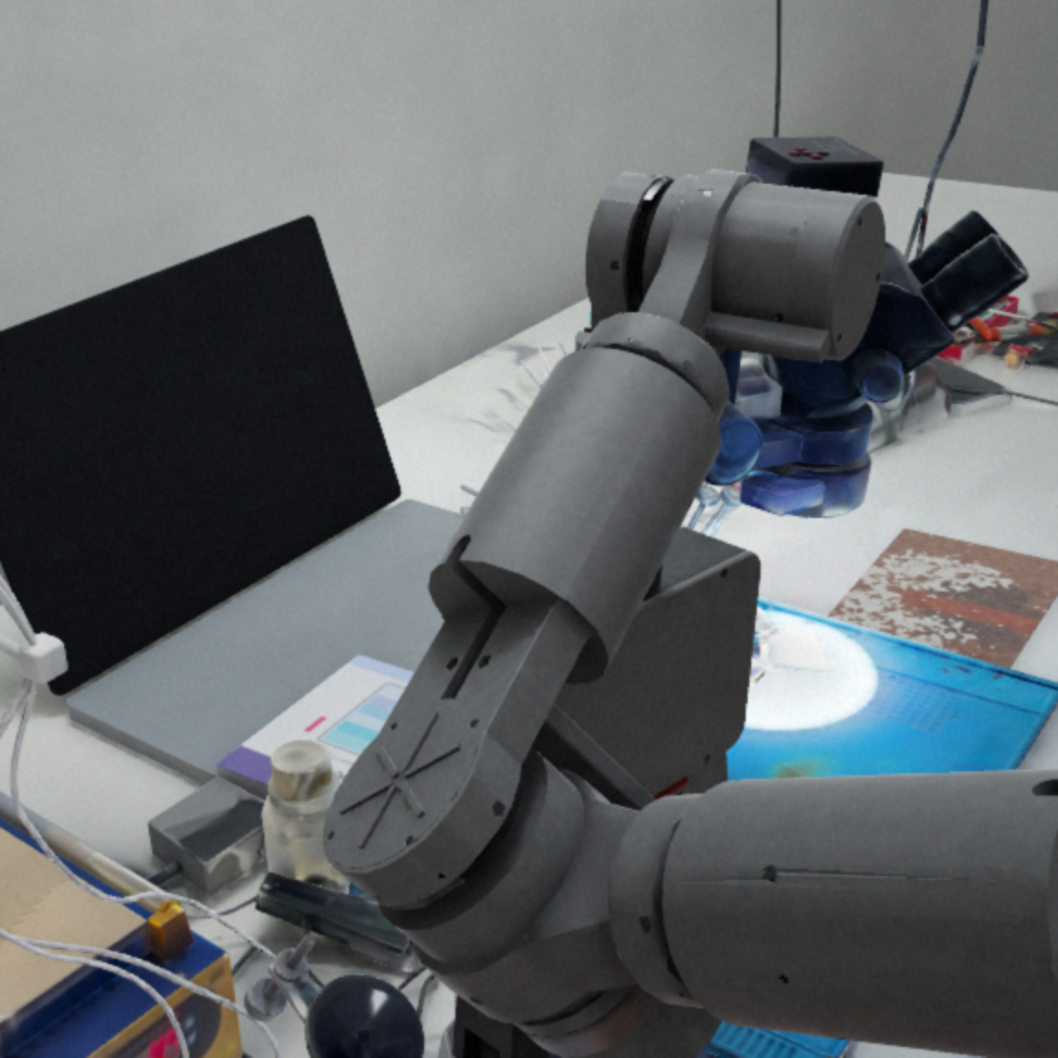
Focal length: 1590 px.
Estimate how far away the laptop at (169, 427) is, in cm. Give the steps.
Actual size: about 28.7 cm
Edges: (116, 286), (233, 595)
Apparent size = sqrt((233 - 116)^2 + (595 - 286)^2) = 330 px
Distance from the camera = focal length * actual size / apparent size = 1590 * 28.7 / 330 = 138.3 cm
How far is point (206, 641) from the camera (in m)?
1.339
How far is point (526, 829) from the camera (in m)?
0.523
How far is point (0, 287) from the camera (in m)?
1.409
